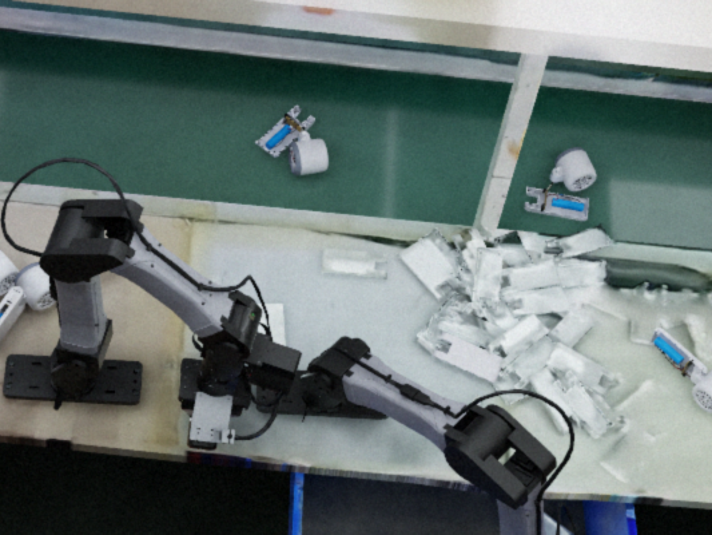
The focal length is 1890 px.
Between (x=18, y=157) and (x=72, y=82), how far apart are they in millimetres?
174

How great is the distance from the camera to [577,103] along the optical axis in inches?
126.16

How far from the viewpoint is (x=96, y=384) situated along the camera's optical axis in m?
2.774

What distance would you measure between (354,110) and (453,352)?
50.6 centimetres

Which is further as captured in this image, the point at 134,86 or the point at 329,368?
the point at 134,86

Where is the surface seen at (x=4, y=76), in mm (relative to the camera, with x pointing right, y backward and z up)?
(-577, -3102, 313)

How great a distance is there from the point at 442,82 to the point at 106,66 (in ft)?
1.857

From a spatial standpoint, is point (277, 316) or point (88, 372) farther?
point (277, 316)

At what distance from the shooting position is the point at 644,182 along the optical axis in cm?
313.0

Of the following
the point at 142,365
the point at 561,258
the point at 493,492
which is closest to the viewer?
the point at 493,492

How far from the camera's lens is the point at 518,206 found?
307.6 centimetres

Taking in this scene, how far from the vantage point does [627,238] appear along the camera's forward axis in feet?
10.056

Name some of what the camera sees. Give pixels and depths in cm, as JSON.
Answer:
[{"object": "white fan", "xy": [572, 173], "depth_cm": 306.4}]

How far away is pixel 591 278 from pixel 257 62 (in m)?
0.677

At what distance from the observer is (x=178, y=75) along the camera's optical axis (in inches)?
123.73

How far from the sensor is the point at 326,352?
2.703m

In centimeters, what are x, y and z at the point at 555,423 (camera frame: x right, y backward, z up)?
(29.9, -283.5, -23.4)

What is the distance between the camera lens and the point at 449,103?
3.174m
